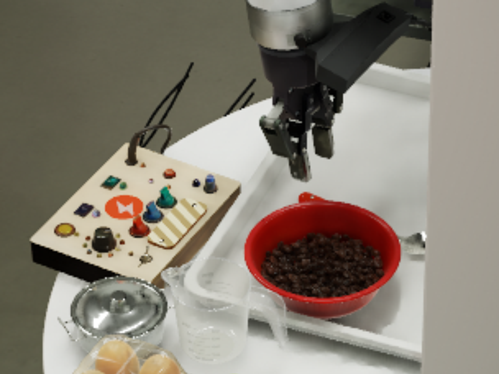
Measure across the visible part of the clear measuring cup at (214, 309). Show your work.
Real span ≈ 10.5 cm
Edge pixels: (176, 319), (277, 295)
Span in the image = √((277 − 176)² + (319 − 295)²) = 104 px
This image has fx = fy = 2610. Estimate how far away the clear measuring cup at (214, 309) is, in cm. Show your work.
Depth = focal length × real span ÷ span in the image = 2610 × 10.5 ÷ 104 = 263.5 cm
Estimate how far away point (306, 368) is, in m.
2.672
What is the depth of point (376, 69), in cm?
302.0
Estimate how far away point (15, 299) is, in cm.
385.5
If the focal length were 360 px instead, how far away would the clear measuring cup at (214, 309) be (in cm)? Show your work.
Depth = focal length × real span ÷ span in the image = 360 × 10.5 ÷ 104 = 36.3 cm
